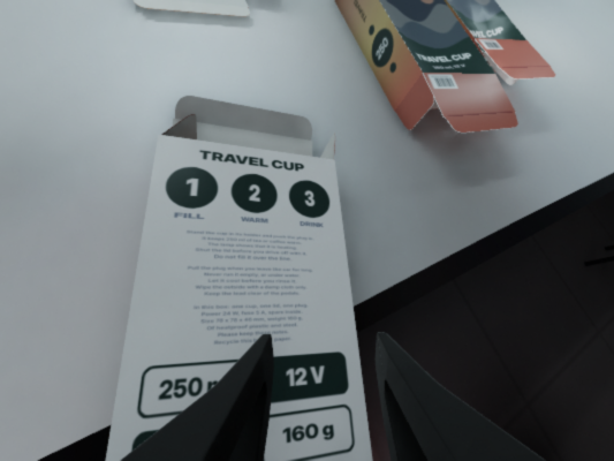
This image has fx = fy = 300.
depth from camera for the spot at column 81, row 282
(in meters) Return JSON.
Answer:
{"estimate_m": 0.190}
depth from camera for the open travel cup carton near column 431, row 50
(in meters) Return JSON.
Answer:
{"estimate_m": 0.346}
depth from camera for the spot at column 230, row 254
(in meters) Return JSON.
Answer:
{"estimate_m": 0.168}
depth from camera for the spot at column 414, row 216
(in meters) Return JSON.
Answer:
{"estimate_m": 0.294}
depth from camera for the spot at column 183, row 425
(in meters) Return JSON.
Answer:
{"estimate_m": 0.058}
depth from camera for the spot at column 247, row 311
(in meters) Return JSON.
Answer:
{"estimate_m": 0.158}
